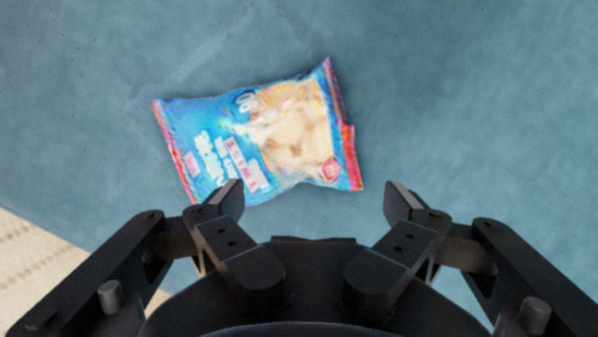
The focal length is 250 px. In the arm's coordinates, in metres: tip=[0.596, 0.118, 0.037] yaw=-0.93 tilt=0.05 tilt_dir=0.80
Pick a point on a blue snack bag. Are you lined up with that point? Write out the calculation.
Blue snack bag: at (232, 137)
Where the gripper would land: (313, 162)
Error right in the image ≈ -0.069 m
Error up in the image ≈ 0.024 m
Image right, in the arm's axes = (cos(yaw), sin(yaw)) = (cos(-0.93), sin(-0.93)) = (0.598, -0.802)
Image up, in the arm's axes = (-sin(yaw), cos(yaw)) = (0.802, 0.598)
Move = error right · image right + error up · image up = -0.069 · (0.598, -0.802) + 0.024 · (0.802, 0.598) = (-0.022, 0.070) m
Goal = tip + move = (0.596, 0.118) + (-0.022, 0.070) = (0.574, 0.188) m
Length of the move = √((-0.022)² + 0.070²) = 0.073 m
Lined up (within 0.02 m)? 0.073 ≥ 0.02, so no
